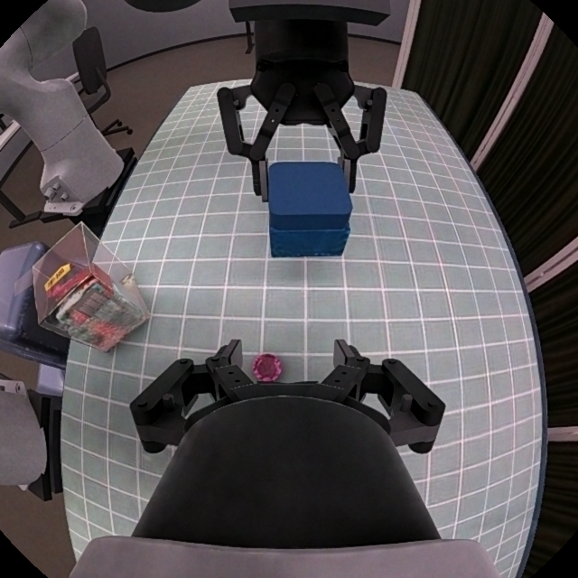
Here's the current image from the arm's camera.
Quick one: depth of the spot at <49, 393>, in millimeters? 544
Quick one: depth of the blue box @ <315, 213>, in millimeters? 175
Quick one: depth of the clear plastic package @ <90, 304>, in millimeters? 203
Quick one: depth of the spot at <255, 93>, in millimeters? 161
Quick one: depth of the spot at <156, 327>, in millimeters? 287
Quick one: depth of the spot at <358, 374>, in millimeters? 121
